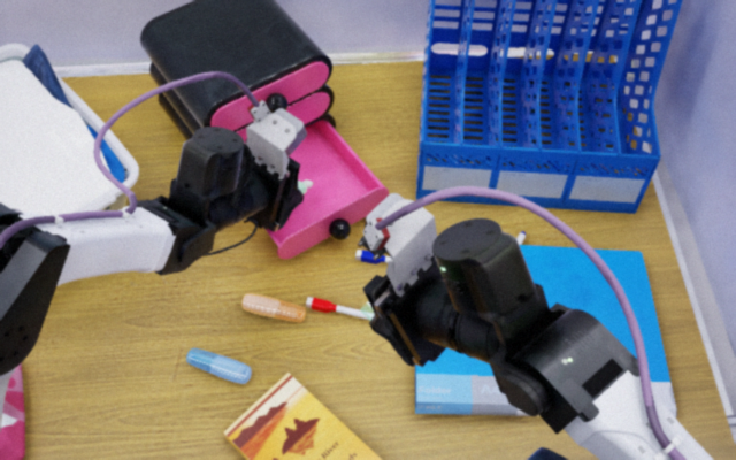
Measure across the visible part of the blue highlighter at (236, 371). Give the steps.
True size: about 5.1 cm
Opposite edges: (212, 363), (250, 376)
Size in pixels = sqrt((250 - 212)^2 + (376 - 363)^2) = 40 px
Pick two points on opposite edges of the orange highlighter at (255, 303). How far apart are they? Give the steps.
True size: about 4.7 cm
Opposite edges: (242, 300), (275, 308)
Size in pixels = sqrt((275 - 242)^2 + (308 - 300)^2) = 34 px
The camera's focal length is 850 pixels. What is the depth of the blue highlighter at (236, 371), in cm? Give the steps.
Distance = focal length * true size / size in pixels = 850 * 5.1 / 40 = 108.4 cm
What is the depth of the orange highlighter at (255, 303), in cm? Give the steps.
Distance = focal length * true size / size in pixels = 850 * 4.7 / 34 = 117.5 cm
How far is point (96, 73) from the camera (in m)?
1.402
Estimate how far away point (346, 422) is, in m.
1.035
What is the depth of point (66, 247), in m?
0.720
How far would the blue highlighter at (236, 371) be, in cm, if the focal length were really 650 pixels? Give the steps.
Distance = focal length * true size / size in pixels = 650 * 5.1 / 40 = 82.9 cm
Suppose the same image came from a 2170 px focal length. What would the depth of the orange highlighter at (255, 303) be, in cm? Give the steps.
Distance = focal length * true size / size in pixels = 2170 * 4.7 / 34 = 300.0 cm
